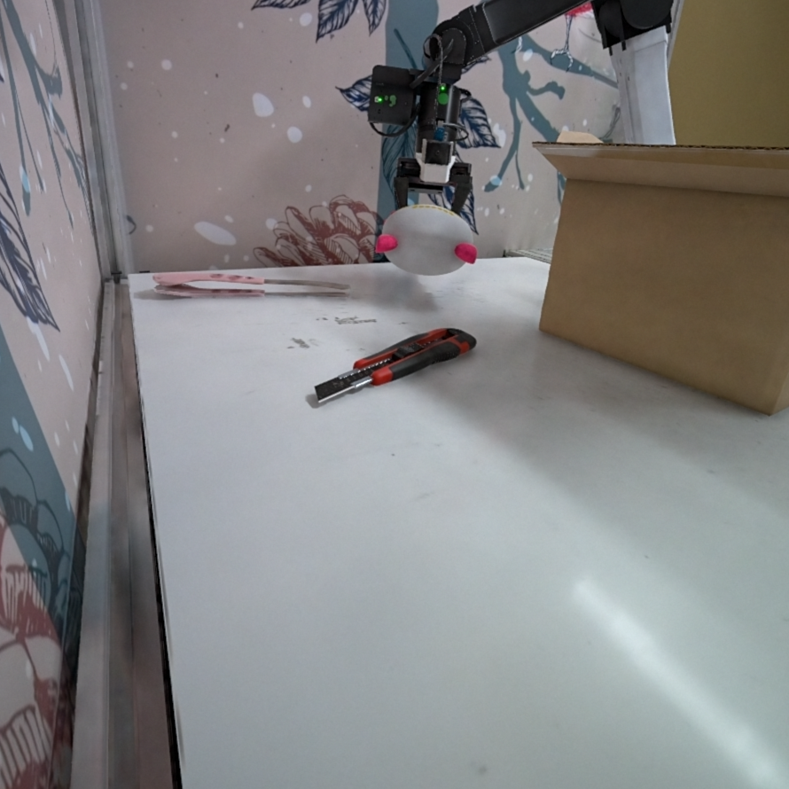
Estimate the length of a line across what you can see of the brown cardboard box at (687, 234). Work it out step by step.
Physical size ~ 19.6 cm
Endpoints: (679, 382), (692, 145)
Apparent size = sqrt((692 - 679)**2 + (382 - 145)**2) = 237 px
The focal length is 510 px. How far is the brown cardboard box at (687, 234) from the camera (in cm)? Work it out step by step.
Depth = focal length * physical size / apparent size = 510 * 19.6 / 237 = 42.2 cm
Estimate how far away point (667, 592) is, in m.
0.229
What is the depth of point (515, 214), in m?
1.055
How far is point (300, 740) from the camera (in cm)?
16.4
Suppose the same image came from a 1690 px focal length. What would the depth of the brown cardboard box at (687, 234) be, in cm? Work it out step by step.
Depth = focal length * physical size / apparent size = 1690 * 19.6 / 237 = 139.8 cm
